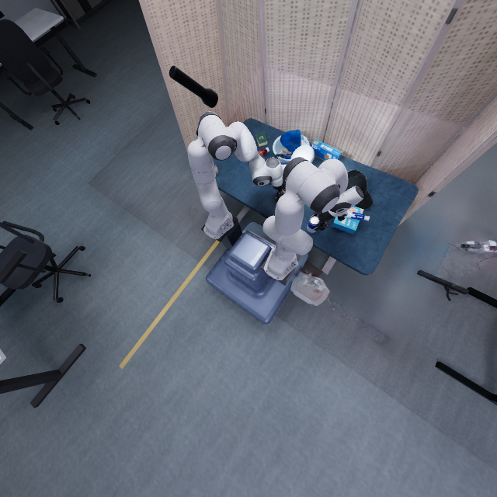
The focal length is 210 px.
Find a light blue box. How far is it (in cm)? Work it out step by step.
Location: (352, 224)
Endpoints: (334, 219), (357, 227)
Size in pixels = sqrt((357 - 334)**2 + (227 - 219)**2) = 24 px
Physical size ~ 14.2 cm
Depth = focal length * physical size / size in pixels = 210 * 14.2 / 24 = 124.2 cm
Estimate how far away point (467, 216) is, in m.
2.037
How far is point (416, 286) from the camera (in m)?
1.874
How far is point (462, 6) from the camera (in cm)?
78.4
